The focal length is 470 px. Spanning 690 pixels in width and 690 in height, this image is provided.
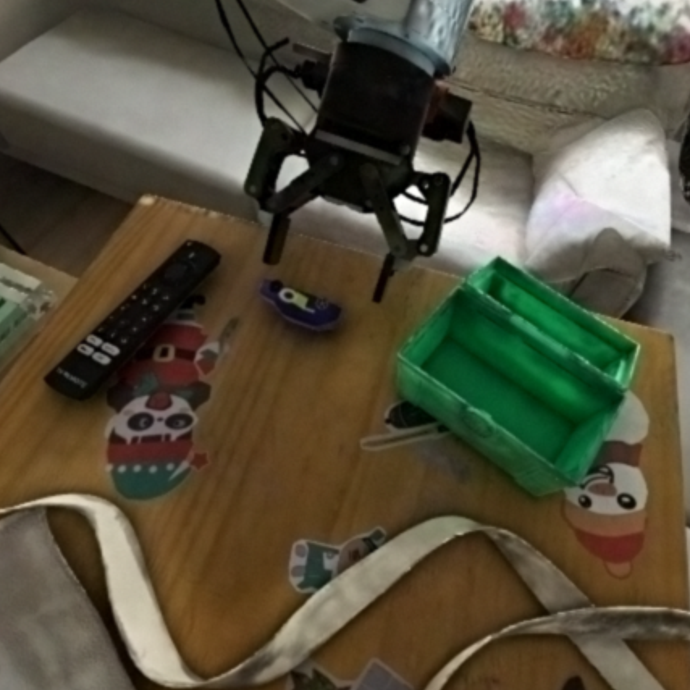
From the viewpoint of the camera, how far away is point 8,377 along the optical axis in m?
0.372

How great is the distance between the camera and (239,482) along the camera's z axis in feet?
1.095

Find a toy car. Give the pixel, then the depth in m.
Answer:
(315, 307), 0.365 m

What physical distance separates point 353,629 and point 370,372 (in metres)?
0.173

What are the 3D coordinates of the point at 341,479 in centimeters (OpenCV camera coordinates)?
(0.1, 9.4, 33.4)

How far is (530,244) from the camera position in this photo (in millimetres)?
1144

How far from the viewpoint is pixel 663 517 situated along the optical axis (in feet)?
1.037

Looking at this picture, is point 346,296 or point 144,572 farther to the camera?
point 346,296

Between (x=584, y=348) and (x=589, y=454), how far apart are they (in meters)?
0.119

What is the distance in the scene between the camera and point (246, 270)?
16.51 inches

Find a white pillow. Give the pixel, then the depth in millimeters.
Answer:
(629, 152), 1109 millimeters

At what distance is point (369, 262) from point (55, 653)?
0.334m

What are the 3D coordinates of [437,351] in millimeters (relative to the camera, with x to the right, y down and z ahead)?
(78, 5, 378)

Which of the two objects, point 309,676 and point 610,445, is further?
point 610,445

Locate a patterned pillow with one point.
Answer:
(682,23)

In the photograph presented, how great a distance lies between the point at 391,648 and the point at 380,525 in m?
0.070

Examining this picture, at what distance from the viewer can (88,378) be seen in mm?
354

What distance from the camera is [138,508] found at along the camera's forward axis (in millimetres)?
327

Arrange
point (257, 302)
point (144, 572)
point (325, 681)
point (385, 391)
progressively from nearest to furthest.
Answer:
point (325, 681)
point (144, 572)
point (385, 391)
point (257, 302)

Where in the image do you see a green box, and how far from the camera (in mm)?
(492, 332), 344 mm

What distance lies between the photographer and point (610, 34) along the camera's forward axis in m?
1.120
